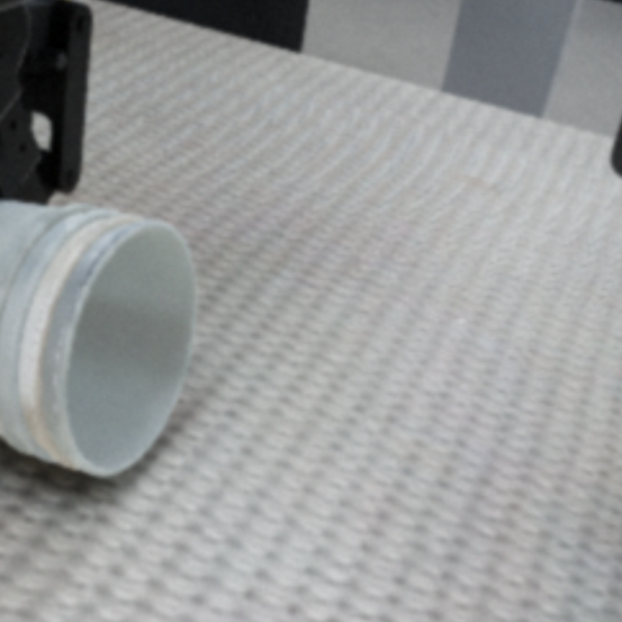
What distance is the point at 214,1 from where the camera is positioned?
81.4cm

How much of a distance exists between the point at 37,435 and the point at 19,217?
5.9 cm

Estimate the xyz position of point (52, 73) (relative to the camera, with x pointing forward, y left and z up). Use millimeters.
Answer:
(348, 78, 71)

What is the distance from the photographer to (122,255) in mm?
334

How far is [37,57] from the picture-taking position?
1.123ft

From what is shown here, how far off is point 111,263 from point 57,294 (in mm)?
60

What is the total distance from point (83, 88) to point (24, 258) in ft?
0.292

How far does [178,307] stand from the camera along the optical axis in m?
0.339

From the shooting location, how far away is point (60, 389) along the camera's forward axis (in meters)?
0.277

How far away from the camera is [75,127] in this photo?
0.359 m

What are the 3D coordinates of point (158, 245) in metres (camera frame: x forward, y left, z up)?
(0.324, 0.044, 0.018)

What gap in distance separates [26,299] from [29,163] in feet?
0.218

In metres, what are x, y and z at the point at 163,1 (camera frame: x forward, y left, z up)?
(0.831, 0.106, 0.221)

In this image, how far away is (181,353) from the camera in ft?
1.119

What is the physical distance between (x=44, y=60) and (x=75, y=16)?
16 mm

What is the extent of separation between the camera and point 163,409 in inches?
13.24

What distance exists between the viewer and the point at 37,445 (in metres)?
0.297

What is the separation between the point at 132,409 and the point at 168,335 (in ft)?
0.083
